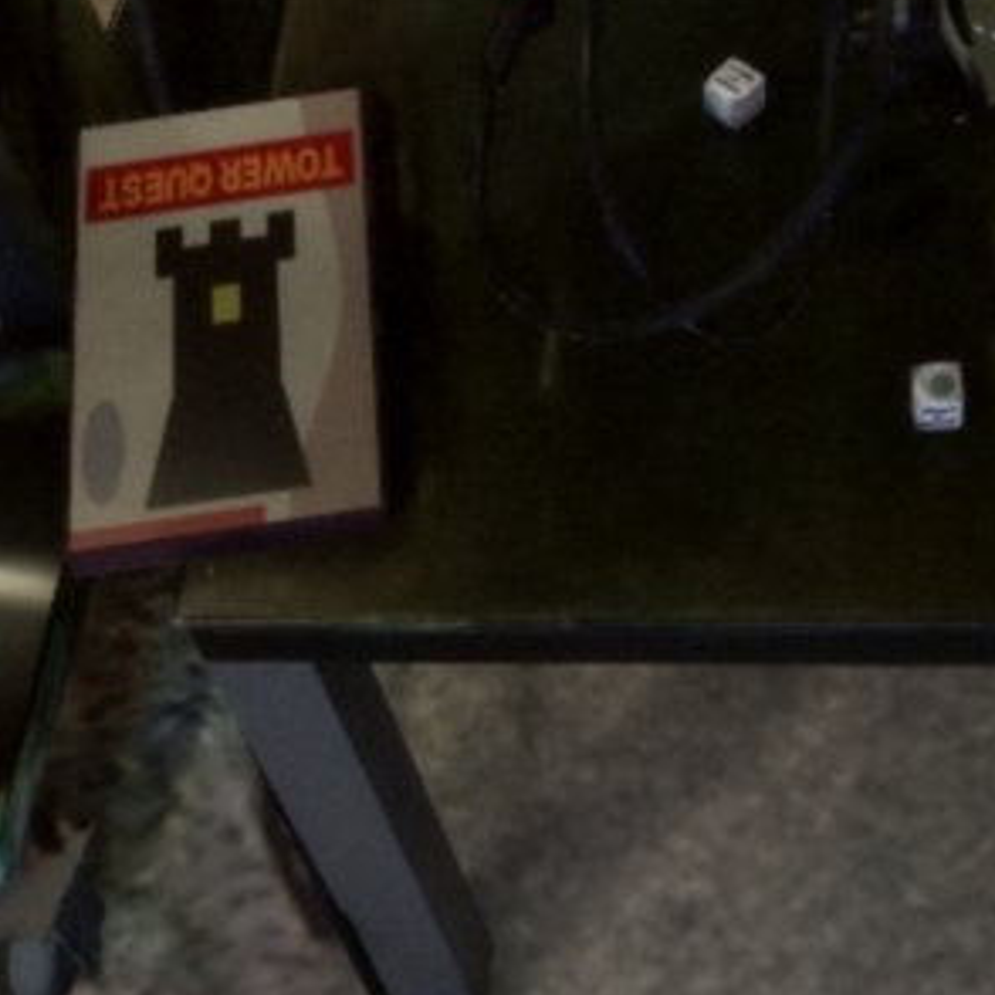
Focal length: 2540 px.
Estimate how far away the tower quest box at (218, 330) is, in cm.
86.9
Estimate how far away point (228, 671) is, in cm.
84.8
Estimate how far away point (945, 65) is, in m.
0.722
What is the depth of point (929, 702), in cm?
119.6
